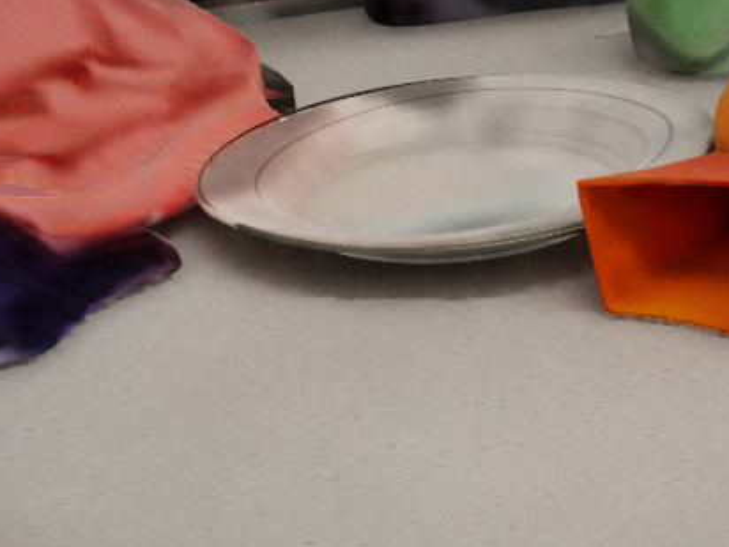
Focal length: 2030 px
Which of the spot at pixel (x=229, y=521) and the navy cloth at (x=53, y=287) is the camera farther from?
navy cloth at (x=53, y=287)
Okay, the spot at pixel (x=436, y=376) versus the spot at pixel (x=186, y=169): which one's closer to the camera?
spot at pixel (x=436, y=376)
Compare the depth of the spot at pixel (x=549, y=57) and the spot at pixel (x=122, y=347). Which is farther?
spot at pixel (x=549, y=57)
